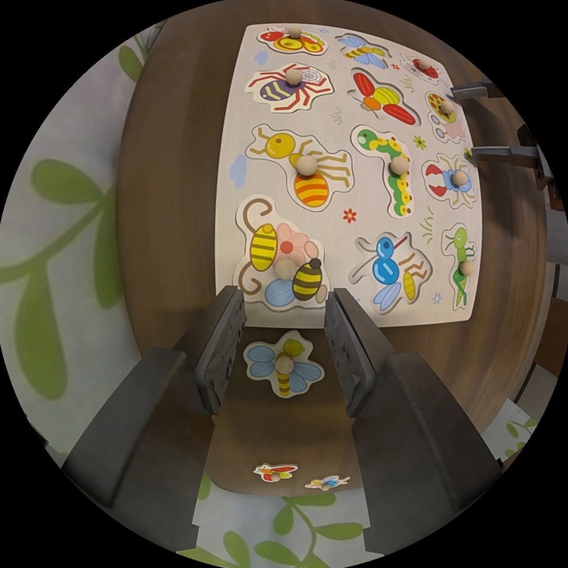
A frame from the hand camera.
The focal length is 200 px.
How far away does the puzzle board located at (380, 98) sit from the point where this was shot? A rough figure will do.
10 centimetres
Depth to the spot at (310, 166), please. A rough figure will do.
10 centimetres
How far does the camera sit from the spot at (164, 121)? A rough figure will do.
11 centimetres
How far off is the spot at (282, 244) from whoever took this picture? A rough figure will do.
12 centimetres
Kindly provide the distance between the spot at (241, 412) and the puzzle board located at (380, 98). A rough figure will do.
30 centimetres
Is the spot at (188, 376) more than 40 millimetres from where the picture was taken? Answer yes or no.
no
